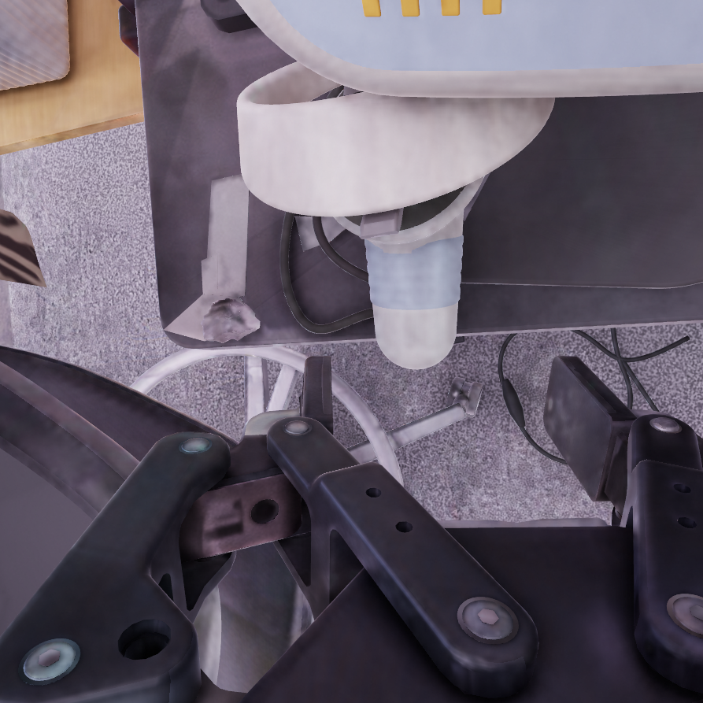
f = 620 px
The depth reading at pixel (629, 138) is 26.4 cm.
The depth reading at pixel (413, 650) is 7.5 cm.
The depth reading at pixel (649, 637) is 7.1 cm.
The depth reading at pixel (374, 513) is 8.9 cm.
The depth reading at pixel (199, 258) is 31.8 cm.
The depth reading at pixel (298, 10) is 11.6 cm.
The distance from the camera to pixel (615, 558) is 9.0 cm.
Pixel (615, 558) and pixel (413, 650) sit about 3.6 cm from each other.
